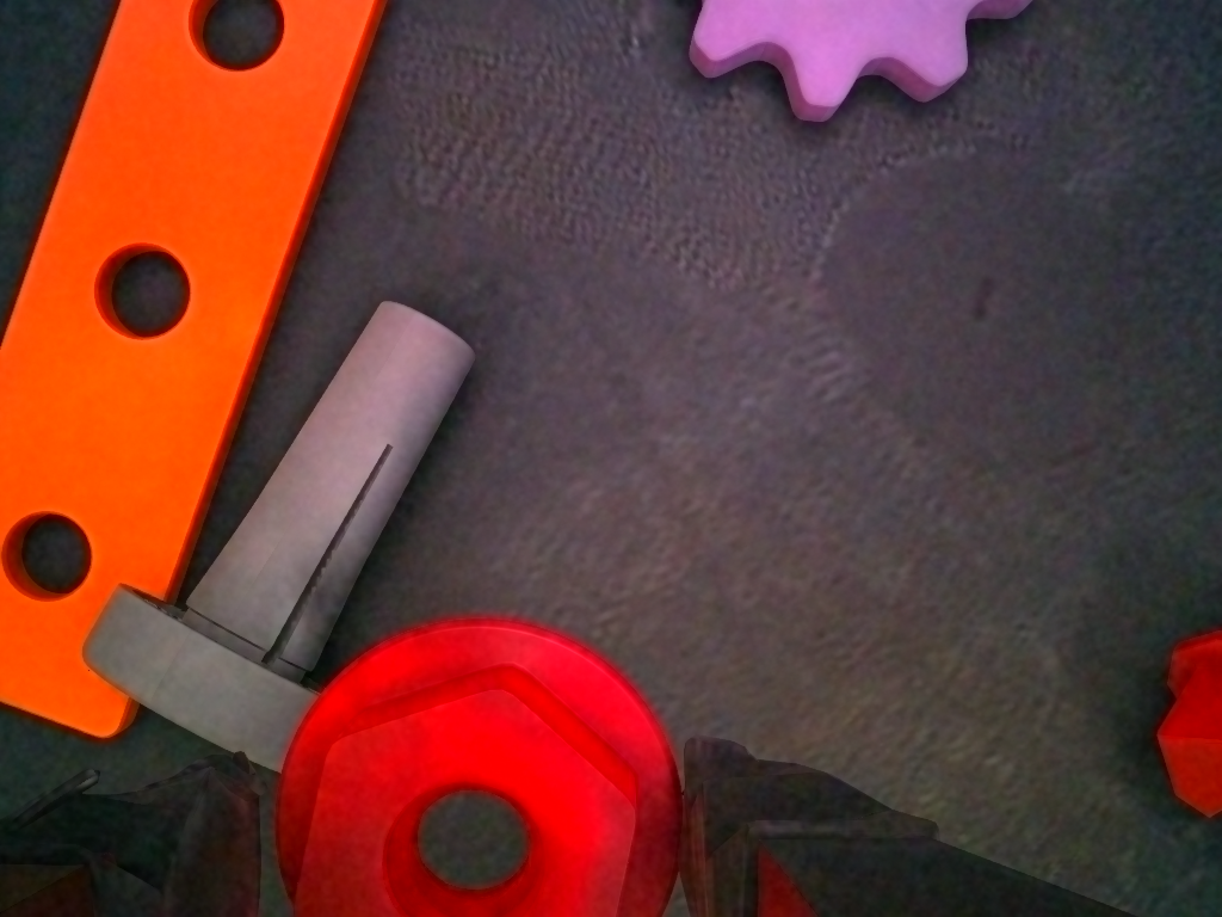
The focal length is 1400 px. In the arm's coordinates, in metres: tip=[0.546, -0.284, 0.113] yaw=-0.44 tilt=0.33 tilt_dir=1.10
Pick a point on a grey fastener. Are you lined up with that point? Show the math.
Grey fastener: pixel (303, 516)
Going straight down, the gripper lands at: (521, 655)
Offset right in the image ≈ -0.025 m
Offset up in the image ≈ 0.020 m
Image right, in the arm's axes = (cos(yaw), sin(yaw)) = (cos(-0.44), sin(-0.44)) = (0.905, -0.426)
Image up, in the arm's axes = (-sin(yaw), cos(yaw)) = (0.426, 0.905)
Move = offset right × image right + offset up × image up = -0.025 × (0.905, -0.426) + 0.020 × (0.426, 0.905) = (-0.014, 0.029) m
New position = tip + move = (0.546, -0.284) + (-0.014, 0.029) = (0.532, -0.255) m
Distance to move = √((-0.014)² + 0.029²) = 0.032 m
Lined up (within 0.02 m)? 0.032 ≥ 0.02, so no
